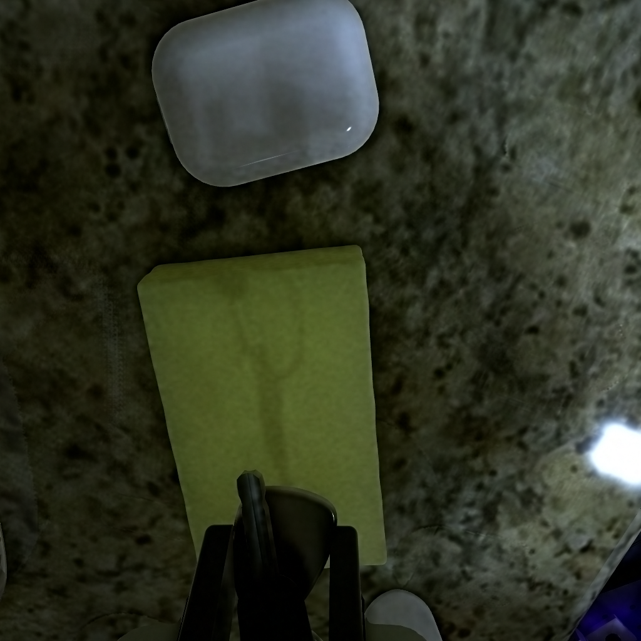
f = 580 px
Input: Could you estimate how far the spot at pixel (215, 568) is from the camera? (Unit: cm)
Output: I'd estimate 12.2 cm.
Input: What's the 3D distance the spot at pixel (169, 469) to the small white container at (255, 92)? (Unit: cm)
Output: It's about 13.6 cm.
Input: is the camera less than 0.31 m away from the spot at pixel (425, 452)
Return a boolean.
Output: True
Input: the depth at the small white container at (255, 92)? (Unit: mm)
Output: Roughly 154 mm from the viewpoint.
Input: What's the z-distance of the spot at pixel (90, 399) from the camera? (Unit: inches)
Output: Its depth is about 8.1 in.
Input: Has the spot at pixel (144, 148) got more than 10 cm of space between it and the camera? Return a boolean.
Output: True
